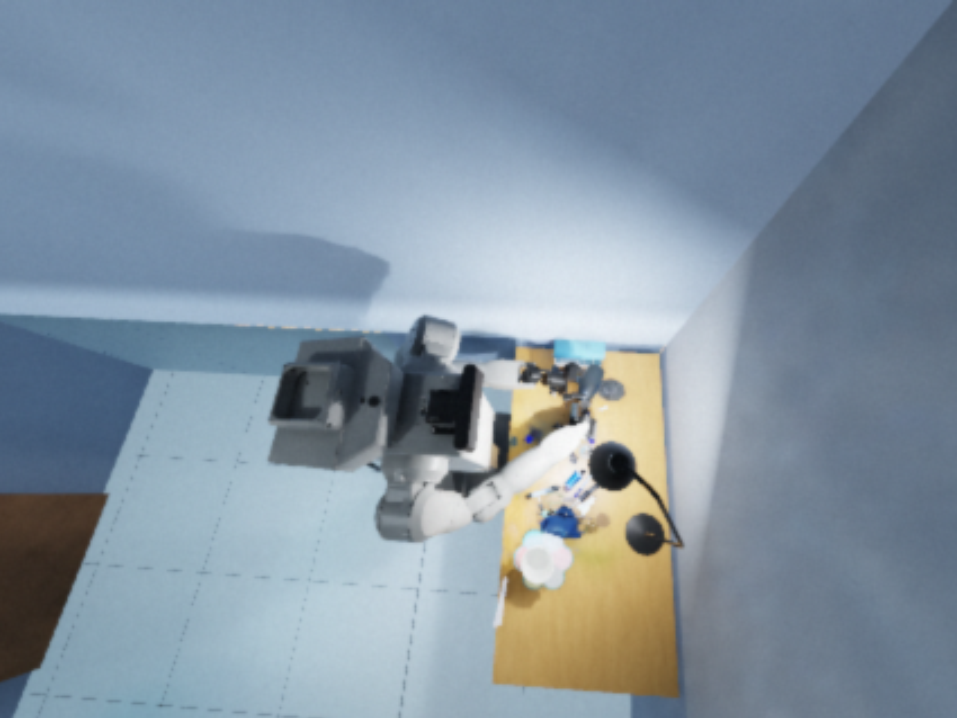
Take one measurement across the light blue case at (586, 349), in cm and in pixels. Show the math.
Real size ≈ 20.9 cm
Edge pixels: (554, 349), (605, 349)
Size in pixels = 605 - 554 = 51 px
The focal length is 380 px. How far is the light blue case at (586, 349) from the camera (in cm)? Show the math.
Depth = focal length * real size / size in pixels = 380 * 20.9 / 51 = 155.7 cm
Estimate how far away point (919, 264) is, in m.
0.51
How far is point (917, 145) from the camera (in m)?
0.52
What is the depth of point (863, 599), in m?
0.57
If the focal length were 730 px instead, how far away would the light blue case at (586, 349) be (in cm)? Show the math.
Depth = focal length * real size / size in pixels = 730 * 20.9 / 51 = 299.2 cm
